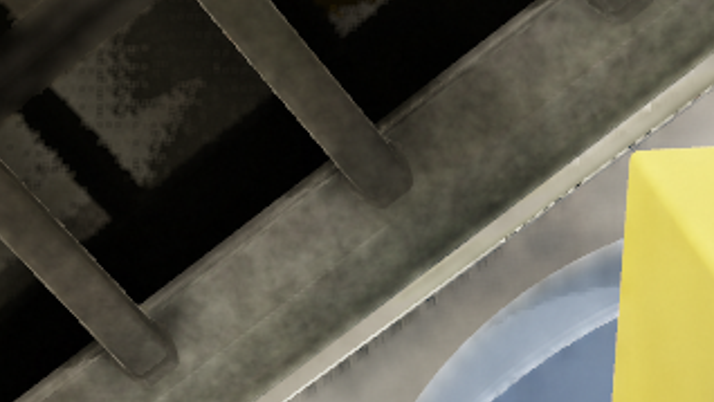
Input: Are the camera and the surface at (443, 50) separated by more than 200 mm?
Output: yes
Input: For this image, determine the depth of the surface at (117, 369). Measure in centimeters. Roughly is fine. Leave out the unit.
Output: 34
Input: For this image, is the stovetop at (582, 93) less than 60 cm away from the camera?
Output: yes
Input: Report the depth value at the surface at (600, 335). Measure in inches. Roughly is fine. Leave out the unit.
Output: 15
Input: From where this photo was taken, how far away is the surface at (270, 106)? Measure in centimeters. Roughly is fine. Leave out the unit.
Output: 36
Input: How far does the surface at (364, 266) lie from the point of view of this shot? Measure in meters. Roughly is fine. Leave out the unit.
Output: 0.34
